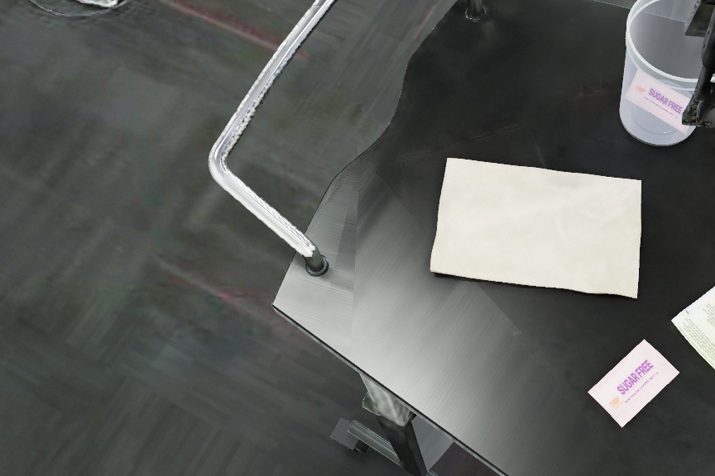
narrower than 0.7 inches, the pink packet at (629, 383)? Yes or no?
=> no
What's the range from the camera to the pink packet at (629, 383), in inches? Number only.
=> 23.3
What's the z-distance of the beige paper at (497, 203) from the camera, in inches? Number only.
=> 26.0
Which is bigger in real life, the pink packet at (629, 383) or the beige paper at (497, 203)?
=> beige paper
